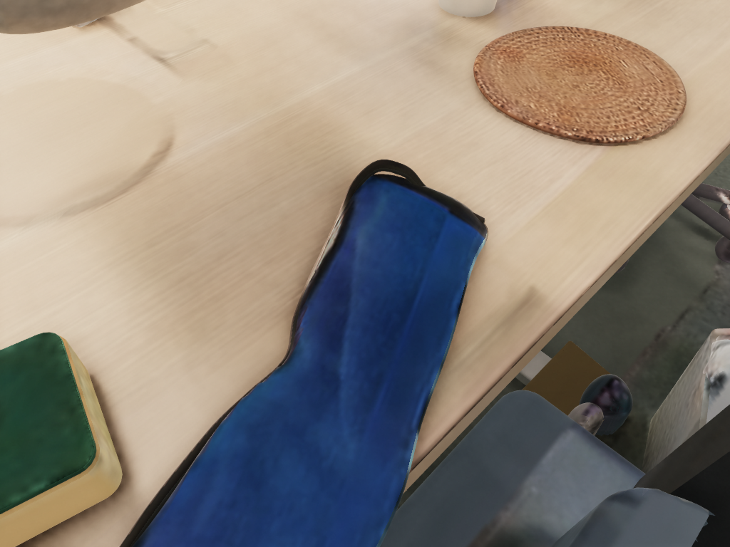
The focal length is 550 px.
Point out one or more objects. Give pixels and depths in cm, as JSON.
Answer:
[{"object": "brown woven coaster", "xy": [578, 81], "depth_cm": 41.4}]

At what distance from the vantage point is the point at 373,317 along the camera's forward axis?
265 mm

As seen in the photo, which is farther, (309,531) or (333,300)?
(333,300)

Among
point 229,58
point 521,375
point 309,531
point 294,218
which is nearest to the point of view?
point 309,531

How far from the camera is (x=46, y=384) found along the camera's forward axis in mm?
220

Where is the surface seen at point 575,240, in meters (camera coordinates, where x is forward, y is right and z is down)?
(0.317, 0.122, -0.019)

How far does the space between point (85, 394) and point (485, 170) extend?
259 mm

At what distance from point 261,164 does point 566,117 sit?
0.214 meters

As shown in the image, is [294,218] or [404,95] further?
[404,95]

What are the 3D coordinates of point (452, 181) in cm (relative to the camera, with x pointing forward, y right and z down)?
(34.8, 5.5, -5.8)

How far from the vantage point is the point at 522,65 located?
0.428 m

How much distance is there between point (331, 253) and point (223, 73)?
217 mm

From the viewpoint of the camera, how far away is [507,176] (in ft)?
1.154

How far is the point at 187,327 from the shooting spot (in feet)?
0.900

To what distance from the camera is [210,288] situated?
0.290 metres

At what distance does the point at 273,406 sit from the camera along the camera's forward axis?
231mm

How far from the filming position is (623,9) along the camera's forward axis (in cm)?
50.1

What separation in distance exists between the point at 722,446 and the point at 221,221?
0.424 metres
